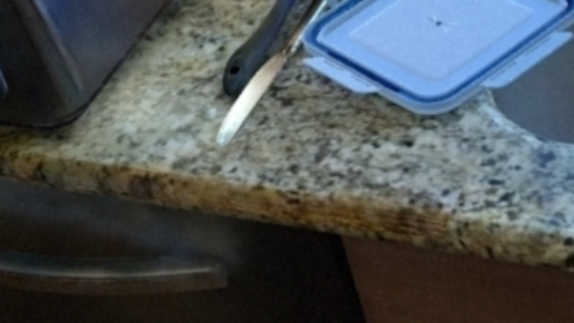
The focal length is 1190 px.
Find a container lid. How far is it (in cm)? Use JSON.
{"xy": [485, 42], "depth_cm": 89.8}
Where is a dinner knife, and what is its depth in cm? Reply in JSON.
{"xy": [266, 73], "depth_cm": 94.4}
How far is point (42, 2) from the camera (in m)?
0.90
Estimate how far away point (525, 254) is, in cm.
75.2
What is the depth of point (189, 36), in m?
1.02
